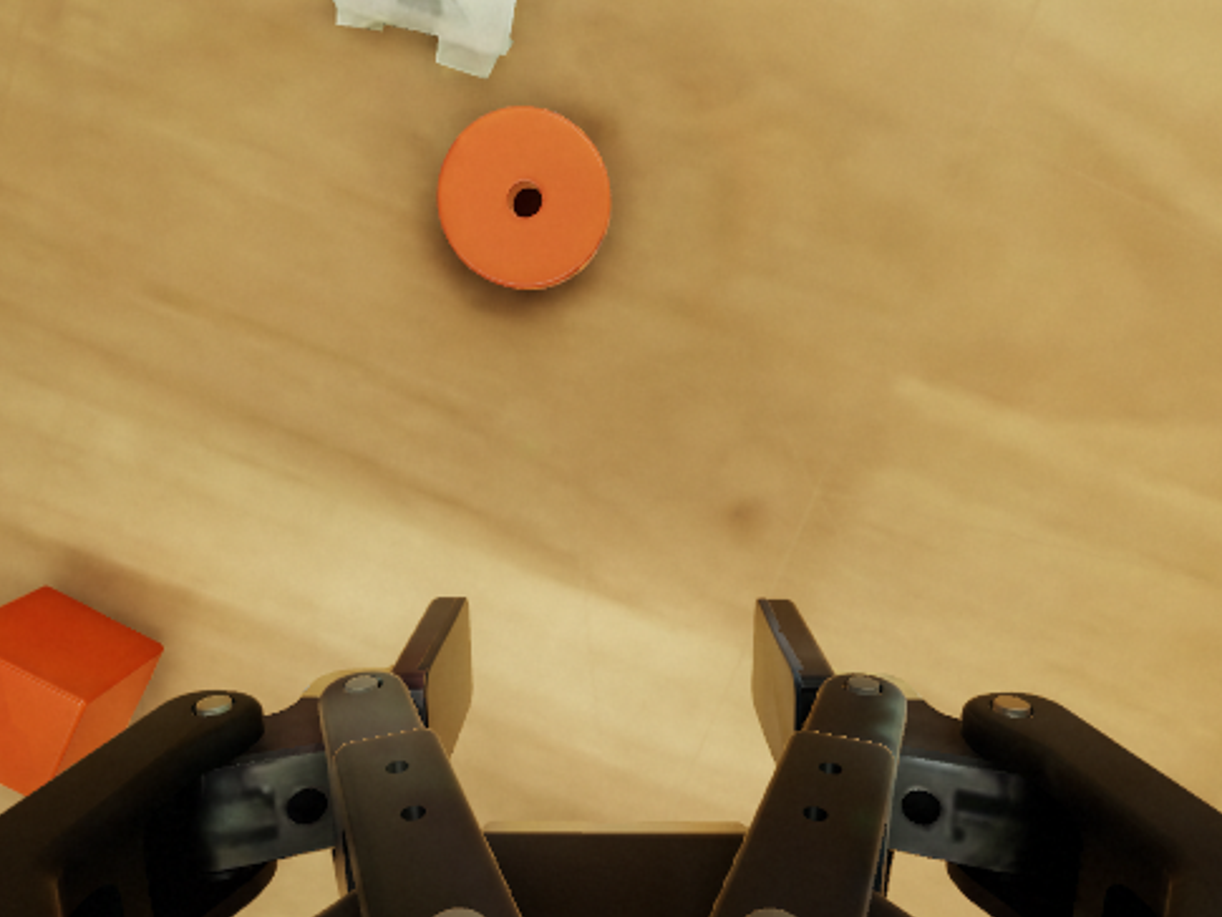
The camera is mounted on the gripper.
> Next, the distance between the red toy cube @ <79, 661> and the orange ring @ <540, 139>. I need it in cm.
15.4
> For my lab report, what is the width of the orange ring @ <540, 139> (cm)?
3.7
> distance camera the red toy cube @ <79, 661>
I need it in cm.
19.3
